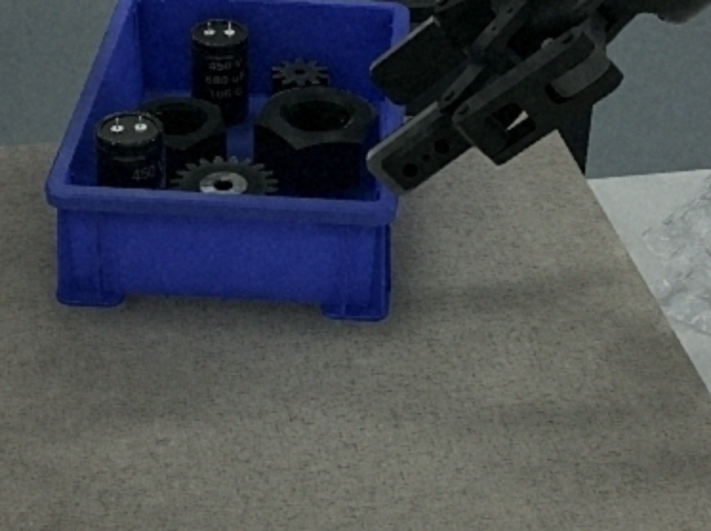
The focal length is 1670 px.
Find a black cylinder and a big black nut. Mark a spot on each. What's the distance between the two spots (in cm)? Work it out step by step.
Black cylinder: at (210, 63), depth ≈ 83.5 cm
Big black nut: at (305, 120), depth ≈ 83.5 cm
Offset across the image ≈ 5.6 cm
Depth offset = 83.5 − 83.5 = 0.0 cm
Total distance = √(offset across the image² + depth offset²) = √(5.6² + 0.0²) = 5.6 cm
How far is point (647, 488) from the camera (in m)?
0.649
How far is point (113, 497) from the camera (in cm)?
62.8
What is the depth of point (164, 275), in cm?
72.7
